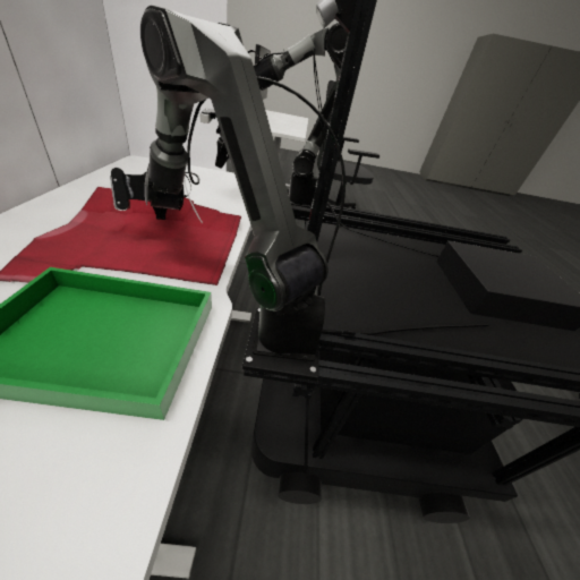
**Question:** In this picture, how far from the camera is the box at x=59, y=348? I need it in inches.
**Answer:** 15.6 in

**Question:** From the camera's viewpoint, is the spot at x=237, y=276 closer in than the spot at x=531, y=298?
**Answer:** No

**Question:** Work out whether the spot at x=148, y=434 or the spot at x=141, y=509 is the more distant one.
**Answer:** The spot at x=148, y=434

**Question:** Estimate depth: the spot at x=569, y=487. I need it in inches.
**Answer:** 42.9 in

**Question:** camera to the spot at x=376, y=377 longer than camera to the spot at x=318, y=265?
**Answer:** Yes

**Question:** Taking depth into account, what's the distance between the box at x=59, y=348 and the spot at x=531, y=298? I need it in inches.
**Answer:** 34.9 in

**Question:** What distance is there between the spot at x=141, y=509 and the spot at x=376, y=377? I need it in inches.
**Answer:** 13.2 in

